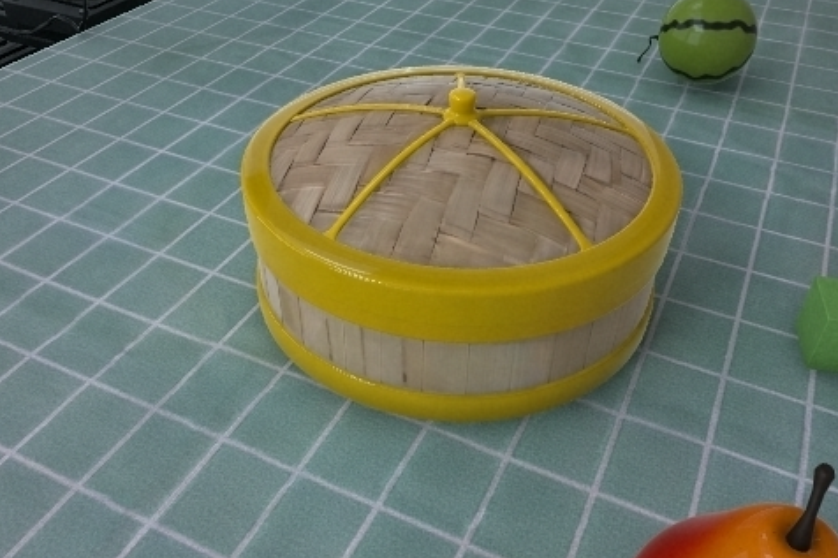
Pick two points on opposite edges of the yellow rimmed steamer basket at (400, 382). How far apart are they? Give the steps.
Real span ~ 18.4 cm
Opposite edges: (266, 322), (640, 340)
Span in the image = sqrt((640 - 266)**2 + (340 - 322)**2) = 374 px
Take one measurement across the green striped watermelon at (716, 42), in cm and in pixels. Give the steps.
Real span ~ 7.4 cm
Opposite edges: (665, 15), (748, 60)
Span in the image = sqrt((748 - 665)**2 + (60 - 15)**2) = 94 px
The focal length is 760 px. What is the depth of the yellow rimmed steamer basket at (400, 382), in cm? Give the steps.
Distance from the camera = focal length * real span / span in the image = 760 * 18.4 / 374 = 37.4 cm
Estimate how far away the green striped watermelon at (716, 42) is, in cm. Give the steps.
Distance from the camera = focal length * real span / span in the image = 760 * 7.4 / 94 = 59.8 cm
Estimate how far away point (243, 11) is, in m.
0.760
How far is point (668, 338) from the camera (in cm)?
39.6
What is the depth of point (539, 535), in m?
0.305
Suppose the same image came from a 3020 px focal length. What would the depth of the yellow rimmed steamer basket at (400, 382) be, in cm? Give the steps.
Distance from the camera = focal length * real span / span in the image = 3020 * 18.4 / 374 = 148.6 cm
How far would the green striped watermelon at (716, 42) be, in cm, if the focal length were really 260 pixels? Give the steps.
Distance from the camera = focal length * real span / span in the image = 260 * 7.4 / 94 = 20.5 cm
